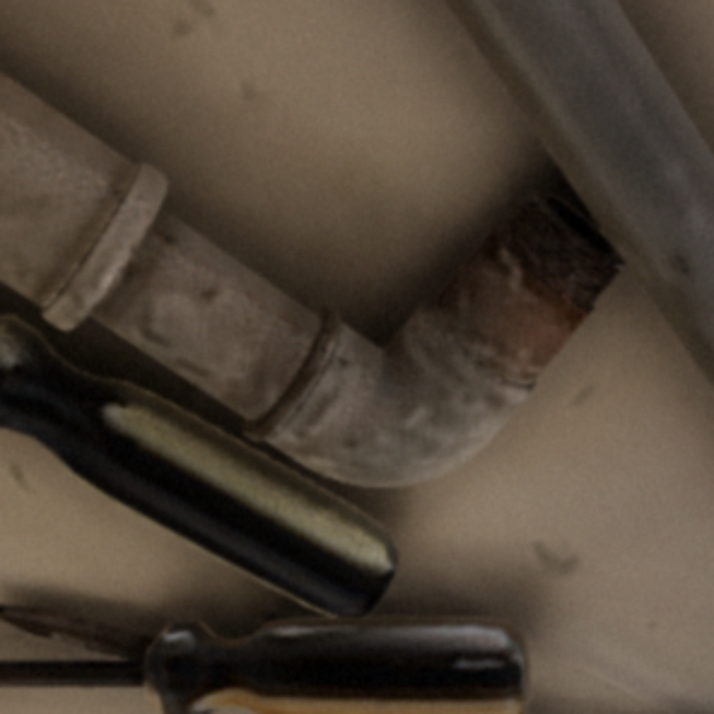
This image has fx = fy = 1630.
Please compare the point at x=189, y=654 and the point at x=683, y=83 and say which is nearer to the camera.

the point at x=683, y=83

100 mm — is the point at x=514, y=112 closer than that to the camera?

nope

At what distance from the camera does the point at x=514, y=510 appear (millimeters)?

326 mm

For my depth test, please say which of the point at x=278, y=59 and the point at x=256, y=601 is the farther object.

the point at x=256, y=601

